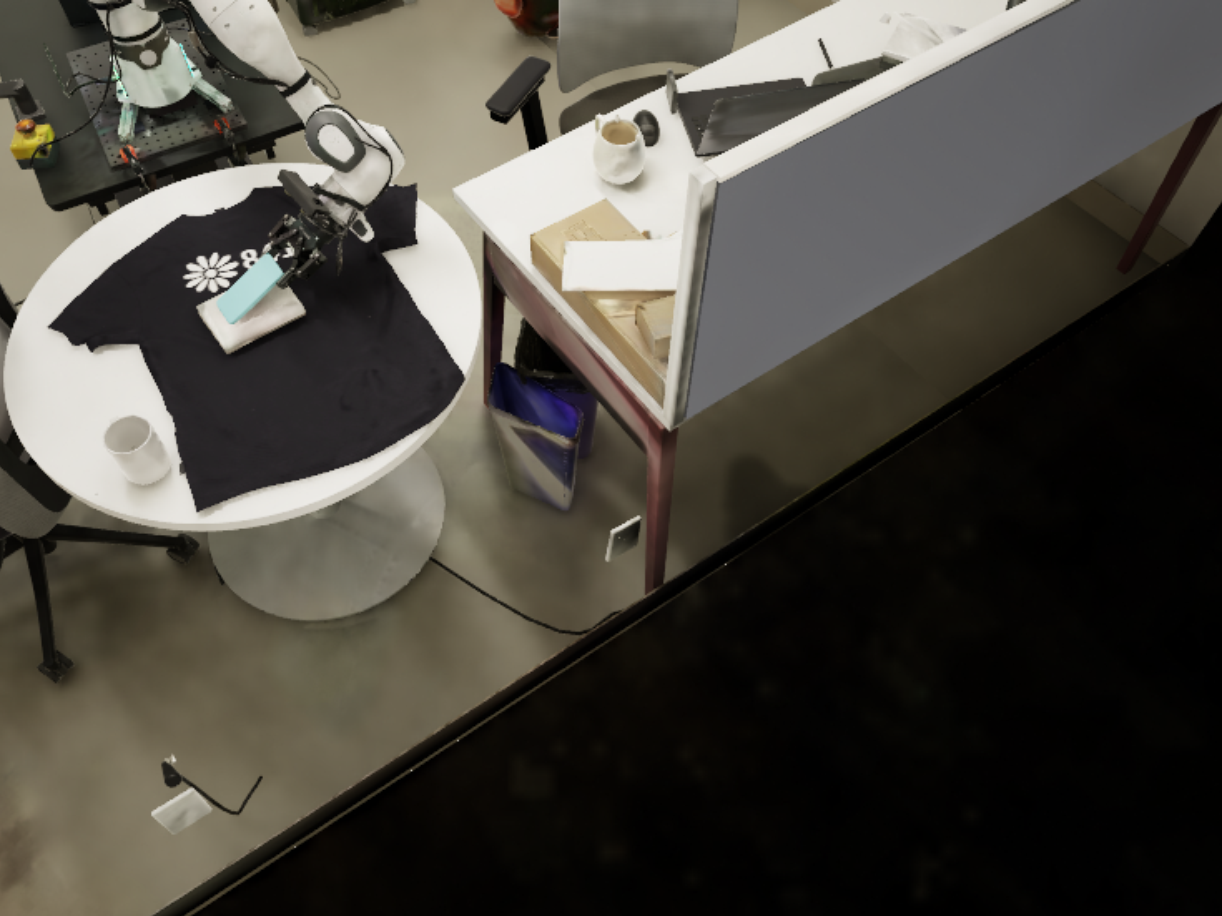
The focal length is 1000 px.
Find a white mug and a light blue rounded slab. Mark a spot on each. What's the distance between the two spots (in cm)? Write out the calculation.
White mug: at (147, 451), depth ≈ 167.4 cm
Light blue rounded slab: at (231, 310), depth ≈ 189.4 cm
Difference in the image plane ≈ 28.3 cm
Depth difference = 189.4 - 167.4 = 22.0 cm
Straight-line distance = √(difference in the image plane² + depth difference²) = √(28.3² + 22.0²) = 35.8 cm
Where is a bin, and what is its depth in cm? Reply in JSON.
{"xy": [526, 446], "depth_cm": 234.9}
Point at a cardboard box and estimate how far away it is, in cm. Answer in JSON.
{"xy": [612, 318], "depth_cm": 181.8}
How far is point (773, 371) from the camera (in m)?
2.783
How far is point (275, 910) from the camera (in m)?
2.051
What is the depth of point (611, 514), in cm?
254.4
